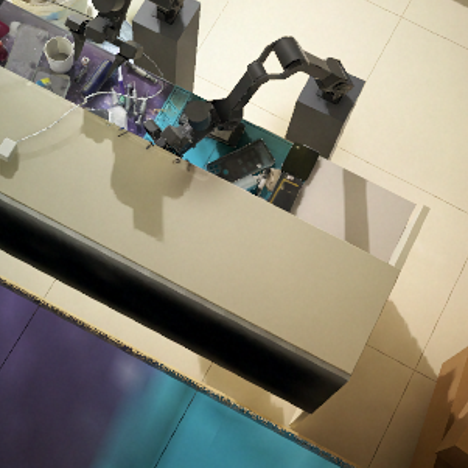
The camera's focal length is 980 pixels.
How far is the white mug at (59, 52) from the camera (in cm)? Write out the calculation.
Actual size ≈ 9.1 cm
Edge pixels: (59, 37), (59, 72)
Size in the image = 72 - 37 = 35 px
Depth = focal length × actual size / size in the image = 980 × 9.1 / 35 = 254.8 cm
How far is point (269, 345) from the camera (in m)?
2.23
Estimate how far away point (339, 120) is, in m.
2.58
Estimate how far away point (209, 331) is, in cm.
241.1
